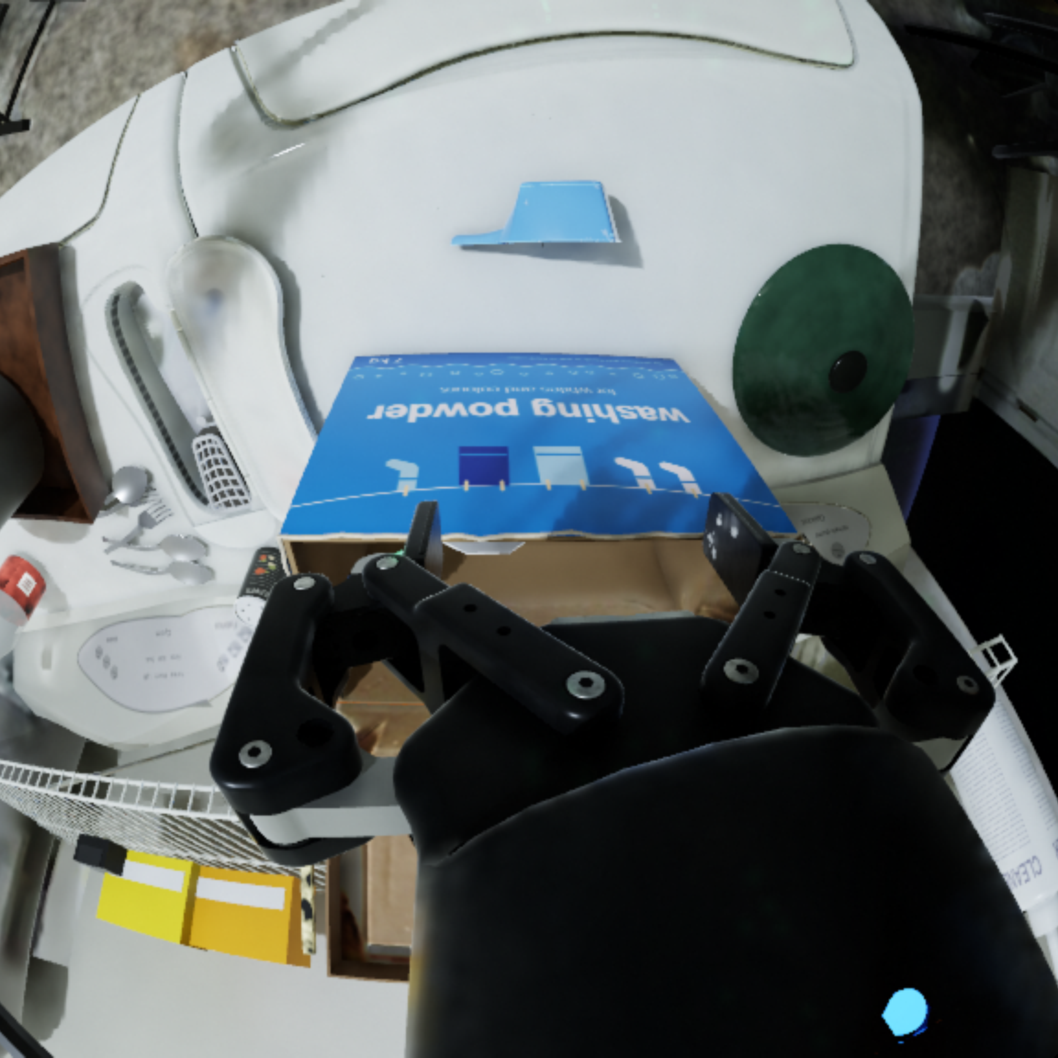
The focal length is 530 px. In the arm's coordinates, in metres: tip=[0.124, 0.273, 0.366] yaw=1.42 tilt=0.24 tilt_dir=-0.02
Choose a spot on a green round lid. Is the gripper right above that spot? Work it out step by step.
Green round lid: pixel (838, 337)
Where the gripper would land: (510, 280)
Offset right in the picture ≈ 0.314 m
Offset up in the picture ≈ -0.025 m
Picture right, in the arm's axes = (cos(yaw), sin(yaw)) = (cos(1.42), sin(1.42)) = (0.150, 0.989)
Picture up, in the arm's axes = (-sin(yaw), cos(yaw)) = (-0.989, 0.150)
Move = offset right × picture right + offset up × picture up = 0.314 × (0.150, 0.989) + (-0.025) × (-0.989, 0.150) = (0.072, 0.307) m
Goal = tip + move = (0.124, 0.273) + (0.072, 0.307) = (0.196, 0.580) m
Distance to move = √(0.072² + 0.307²) = 0.315 m
Lined up (within 0.02 m)? 0.315 ≥ 0.02, so no
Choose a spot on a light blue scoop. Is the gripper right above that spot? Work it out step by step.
Light blue scoop: pixel (546, 208)
Where the gripper would land: (510, 280)
Offset right in the picture ≈ 0.021 m
Offset up in the picture ≈ 0.068 m
Picture right, in the arm's axes = (cos(yaw), sin(yaw)) = (cos(1.42), sin(1.42)) = (0.150, 0.989)
Picture up, in the arm's axes = (-sin(yaw), cos(yaw)) = (-0.989, 0.150)
Move = offset right × picture right + offset up × picture up = 0.021 × (0.150, 0.989) + 0.068 × (-0.989, 0.150) = (-0.064, 0.031) m
Goal = tip + move = (0.124, 0.273) + (-0.064, 0.031) = (0.060, 0.304) m
Distance to move = √((-0.064)² + 0.031²) = 0.071 m
Lined up (within 0.02 m)? 0.071 ≥ 0.02, so no
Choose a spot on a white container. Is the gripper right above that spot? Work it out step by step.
White container: pixel (217, 281)
Where the gripper would land: (510, 280)
Offset right in the picture ≈ -0.246 m
Offset up in the picture ≈ 0.030 m
Picture right, in the arm's axes = (cos(yaw), sin(yaw)) = (cos(1.42), sin(1.42)) = (0.150, 0.989)
Picture up, in the arm's axes = (-sin(yaw), cos(yaw)) = (-0.989, 0.150)
Move = offset right × picture right + offset up × picture up = -0.246 × (0.150, 0.989) + 0.030 × (-0.989, 0.150) = (-0.067, -0.239) m
Goal = tip + move = (0.124, 0.273) + (-0.067, -0.239) = (0.057, 0.034) m
Distance to move = √((-0.067)² + (-0.239)²) = 0.248 m
Lined up (within 0.02 m)? 0.248 ≥ 0.02, so no
